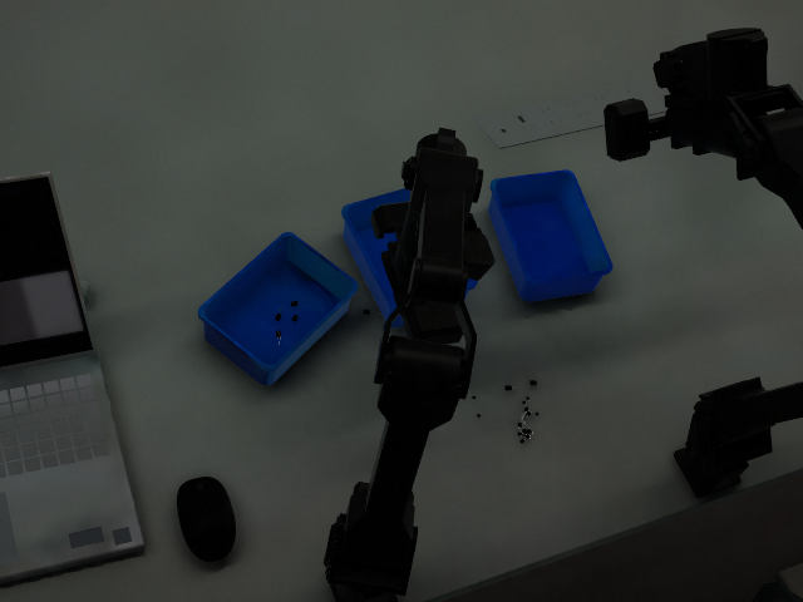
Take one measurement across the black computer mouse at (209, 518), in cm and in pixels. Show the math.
Actual size ~ 6.0 cm
Opposite edges: (180, 526), (234, 513)
Size in pixels = sqrt((234 - 180)**2 + (526 - 513)**2) = 56 px
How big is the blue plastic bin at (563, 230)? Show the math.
Actual size ~ 17.8 cm
Opposite edges: (526, 174), (571, 295)
Size in pixels = sqrt((571 - 526)**2 + (295 - 174)**2) = 129 px
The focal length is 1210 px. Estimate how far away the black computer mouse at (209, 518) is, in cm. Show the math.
Distance from the camera = focal length * actual size / size in pixels = 1210 * 6.0 / 56 = 129.6 cm
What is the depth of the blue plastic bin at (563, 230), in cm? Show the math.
Distance from the camera = focal length * actual size / size in pixels = 1210 * 17.8 / 129 = 167.0 cm
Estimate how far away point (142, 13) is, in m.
1.75
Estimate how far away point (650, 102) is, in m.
1.81
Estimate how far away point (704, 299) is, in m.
1.63
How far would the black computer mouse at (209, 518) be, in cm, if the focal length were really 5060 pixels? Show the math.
Distance from the camera = focal length * actual size / size in pixels = 5060 * 6.0 / 56 = 542.1 cm
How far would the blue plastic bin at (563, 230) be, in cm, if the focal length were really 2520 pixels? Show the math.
Distance from the camera = focal length * actual size / size in pixels = 2520 * 17.8 / 129 = 347.7 cm
